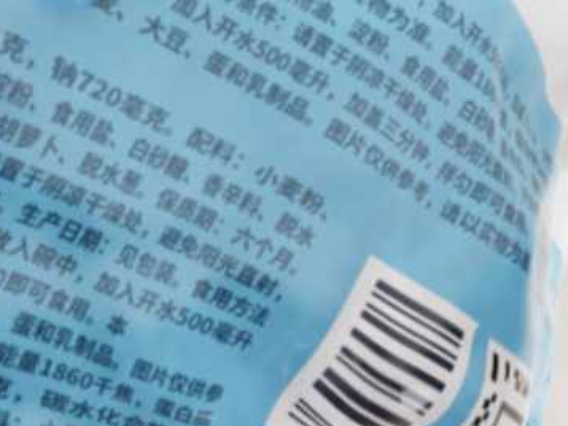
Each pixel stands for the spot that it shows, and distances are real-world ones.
distance from point (511, 374) to point (271, 134) is roughly 0.04 metres
The depth of point (511, 374) is 0.10 metres.
In camera coordinates, point (454, 123) has a depth of 0.09 metres.
From point (514, 19) to point (280, 272) it is 0.04 metres.
Going straight from point (454, 123) to point (136, 391) covers 0.04 metres.
Looking through the camera, point (422, 102) is about 0.09 metres away.
From where the picture was taken, point (136, 391) is about 0.09 metres away.
The distance from the camera to point (280, 272) comes out to 0.09 metres.
